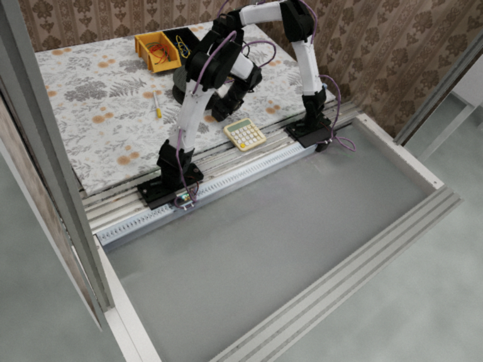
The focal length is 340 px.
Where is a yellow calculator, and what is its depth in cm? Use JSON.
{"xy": [237, 133], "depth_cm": 123.2}
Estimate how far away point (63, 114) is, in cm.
115.3
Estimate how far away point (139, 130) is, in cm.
117.6
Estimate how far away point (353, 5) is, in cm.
134.4
